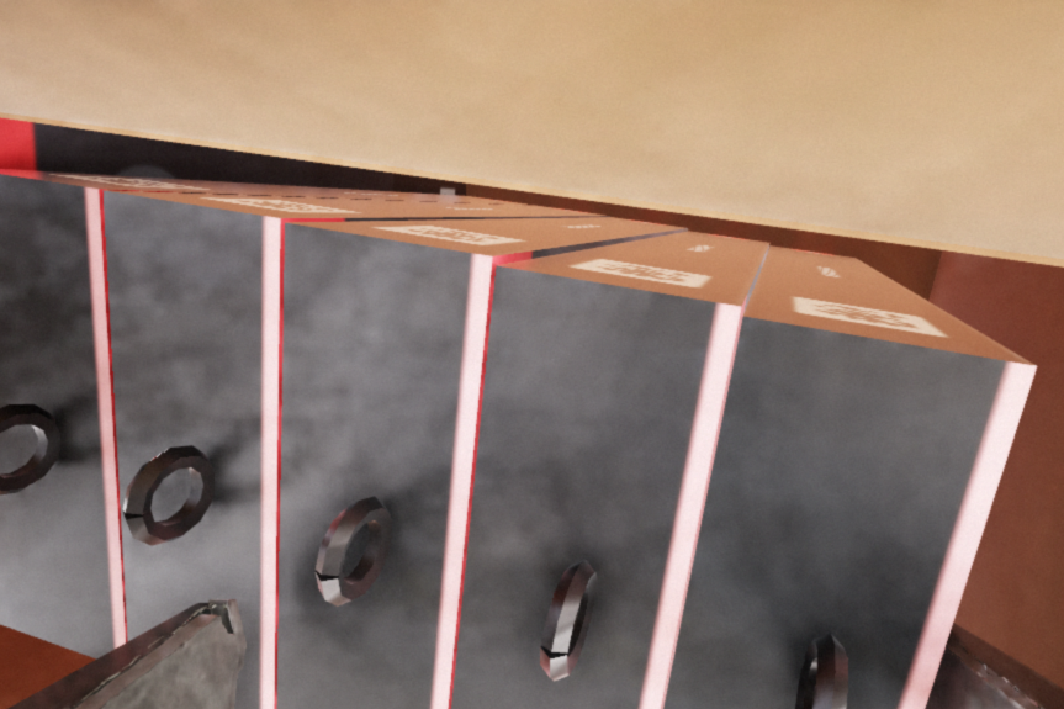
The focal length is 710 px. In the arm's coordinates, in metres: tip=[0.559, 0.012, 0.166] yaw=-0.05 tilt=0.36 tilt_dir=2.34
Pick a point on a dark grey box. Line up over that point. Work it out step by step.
Dark grey box: pixel (68, 488)
Going straight down, the gripper lands at: (702, 375)
Gap right in the picture ≈ -0.079 m
Gap up in the picture ≈ 0.014 m (measured in the arm's xy plane; from this camera angle, the point appears below the landing spot)
Picture right, in the arm's axes = (cos(yaw), sin(yaw)) = (cos(-0.05), sin(-0.05)) = (0.999, -0.050)
Picture up, in the arm's axes = (-sin(yaw), cos(yaw)) = (0.050, 0.999)
Move = gap right · picture right + gap up · picture up = -0.079 · (0.999, -0.050) + 0.014 · (0.050, 0.999) = (-0.078, 0.018) m
Goal = tip + move = (0.559, 0.012) + (-0.078, 0.018) = (0.481, 0.030) m
Length of the move = √((-0.078)² + 0.018²) = 0.080 m
Lined up to begin with (within 0.02 m)? 0.080 ≥ 0.02, so no
